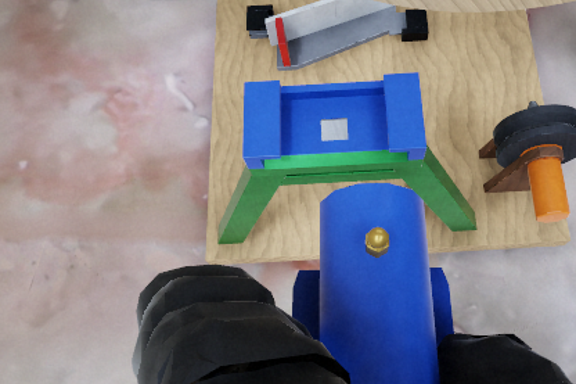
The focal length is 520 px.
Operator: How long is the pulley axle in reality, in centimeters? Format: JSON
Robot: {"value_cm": 2.8}
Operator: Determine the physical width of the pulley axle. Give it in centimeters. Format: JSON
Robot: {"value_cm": 1.4}
